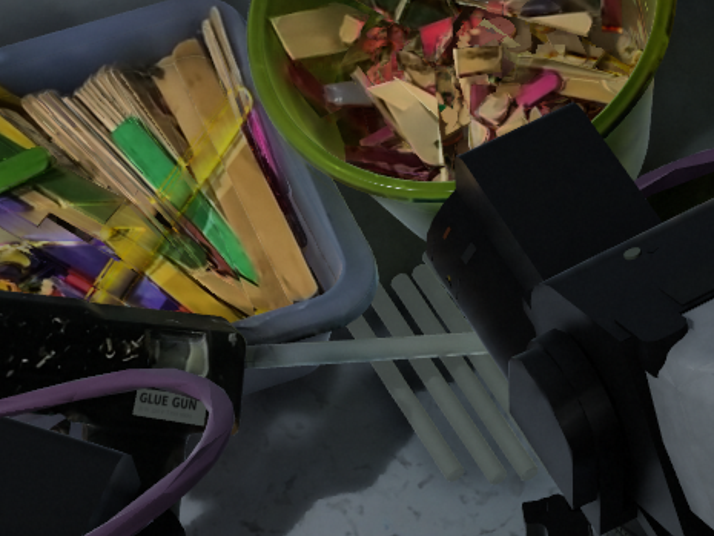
- viewer distance to point [528, 183]: 72 centimetres
- point [33, 226] vs point [467, 315] closest: point [467, 315]
- point [556, 123] depth: 73 centimetres
- 3D distance between point [561, 2] and point [556, 123]: 27 centimetres
- Euclidean point [33, 226]–point [386, 0]: 15 centimetres
- point [228, 9] depth estimate: 103 centimetres
